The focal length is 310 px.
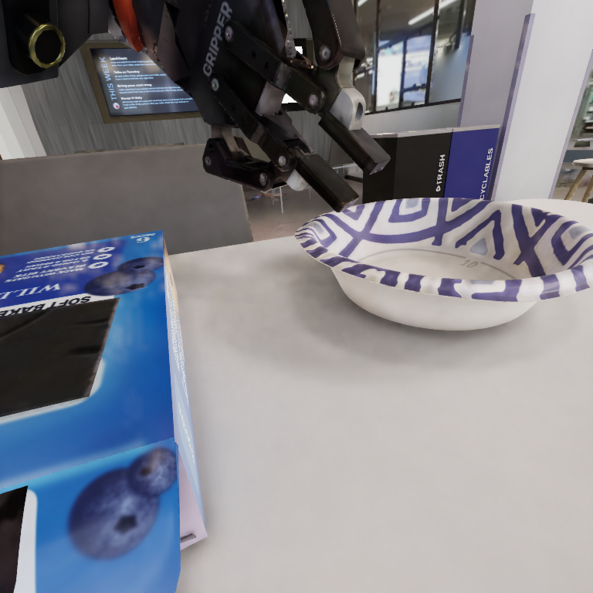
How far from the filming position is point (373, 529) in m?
0.077

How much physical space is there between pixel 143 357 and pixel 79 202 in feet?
1.623

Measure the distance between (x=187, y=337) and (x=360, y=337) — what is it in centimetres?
8.5

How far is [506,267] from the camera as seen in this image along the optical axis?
0.190m

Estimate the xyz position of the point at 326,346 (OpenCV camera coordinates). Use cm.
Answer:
(1.4, 2.3, 14.2)

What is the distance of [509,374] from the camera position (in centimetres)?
11.9

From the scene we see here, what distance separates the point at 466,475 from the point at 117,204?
1.734ft

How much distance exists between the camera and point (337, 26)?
136 millimetres

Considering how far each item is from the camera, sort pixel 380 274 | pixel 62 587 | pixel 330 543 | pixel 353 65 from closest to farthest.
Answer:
1. pixel 62 587
2. pixel 330 543
3. pixel 380 274
4. pixel 353 65

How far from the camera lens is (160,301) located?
101 mm

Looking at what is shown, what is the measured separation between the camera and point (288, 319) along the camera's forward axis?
0.165 meters

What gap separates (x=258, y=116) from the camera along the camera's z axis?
0.573 ft

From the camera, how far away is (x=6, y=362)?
0.075 meters

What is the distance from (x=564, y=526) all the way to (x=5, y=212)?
620 mm

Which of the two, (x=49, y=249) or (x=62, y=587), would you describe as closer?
(x=62, y=587)

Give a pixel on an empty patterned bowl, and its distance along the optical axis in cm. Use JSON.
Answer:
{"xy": [391, 258], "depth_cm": 22.5}

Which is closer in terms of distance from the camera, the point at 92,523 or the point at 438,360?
the point at 92,523

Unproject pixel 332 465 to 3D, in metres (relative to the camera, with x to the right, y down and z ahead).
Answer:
(0.011, 0.050, 0.092)
